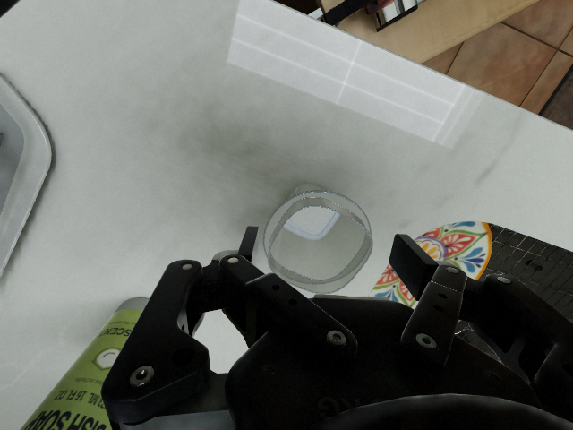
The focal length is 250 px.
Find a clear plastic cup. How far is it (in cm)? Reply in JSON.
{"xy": [312, 258], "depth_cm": 21.0}
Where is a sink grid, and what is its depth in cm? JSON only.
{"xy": [538, 268], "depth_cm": 51.6}
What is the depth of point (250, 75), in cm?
17.8
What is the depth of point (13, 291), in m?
0.260
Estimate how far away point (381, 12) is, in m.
0.298
